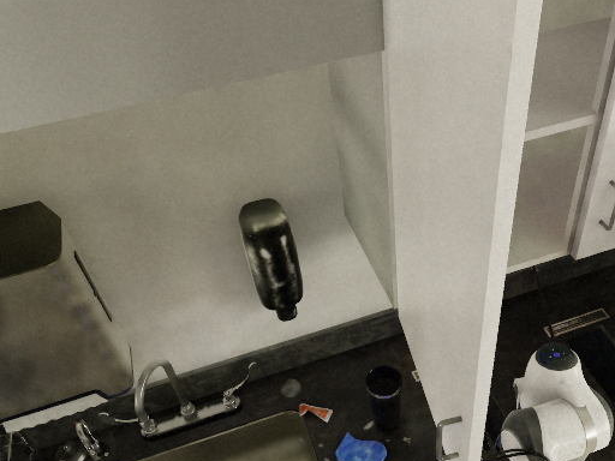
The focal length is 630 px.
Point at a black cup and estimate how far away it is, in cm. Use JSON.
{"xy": [384, 396], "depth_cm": 145.4}
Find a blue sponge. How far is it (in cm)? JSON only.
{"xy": [371, 449], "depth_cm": 151.5}
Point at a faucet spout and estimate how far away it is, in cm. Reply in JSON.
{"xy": [139, 401], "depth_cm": 134.1}
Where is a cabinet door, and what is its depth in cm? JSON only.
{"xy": [483, 53], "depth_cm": 49.0}
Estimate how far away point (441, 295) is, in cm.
81.0
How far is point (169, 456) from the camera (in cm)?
158.7
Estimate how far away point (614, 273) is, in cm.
191.5
